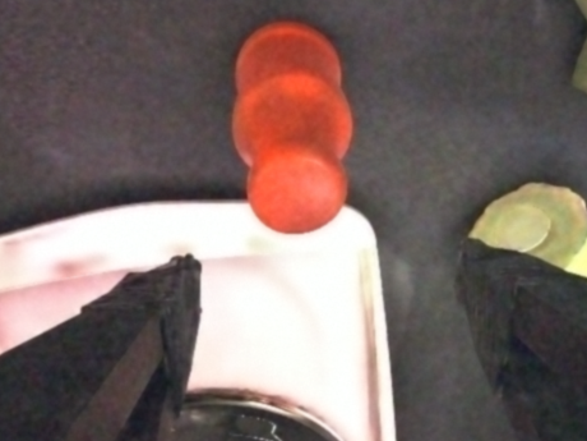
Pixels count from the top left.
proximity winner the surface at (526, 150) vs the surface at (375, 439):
the surface at (526, 150)
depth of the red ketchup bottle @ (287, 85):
0.177 m
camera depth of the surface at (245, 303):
0.263 m
